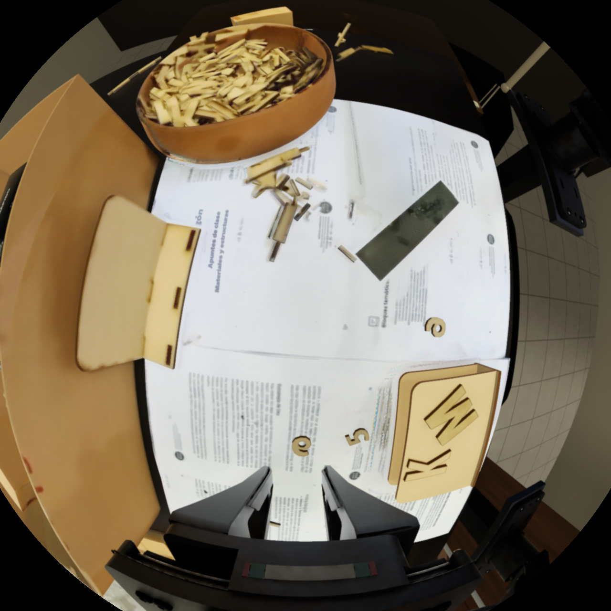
- how far away is the dark grey rectangular plate near (388, 253) from the round brown bowl near (266, 129)
Answer in millimetres. Reply in plain English.
- That's roughly 113 mm.
- What's the camera depth reading for the pale yellow strip near (200, 88) (millimetres)? Reply in plain English.
- The camera is 125 mm from the pale yellow strip near (200, 88).
- how far is the light wooden stand near (130, 247) from the pale yellow strip near (200, 88) in real life
Answer in millimetres. Reply in plain English.
- 136 mm or so.
- Give the depth of the light wooden stand near (130, 247) relative to the camera. Answer in millimetres. Reply in plain English.
- It's about 124 mm away.
- Would the dark grey rectangular plate near (388, 253) be more than 60 mm from the camera in this shot? (Y/N)
- Y
- does the camera sit more than 50 mm from the round brown bowl near (266, 129)
(Y/N)
- Y
- Point (82, 224): more than 38 mm from the lens or not? (Y/N)
- Y
- Looking at this photo, what's the depth of point (309, 350) (millimetres)? Reply in plain English.
- Estimated at 154 mm.
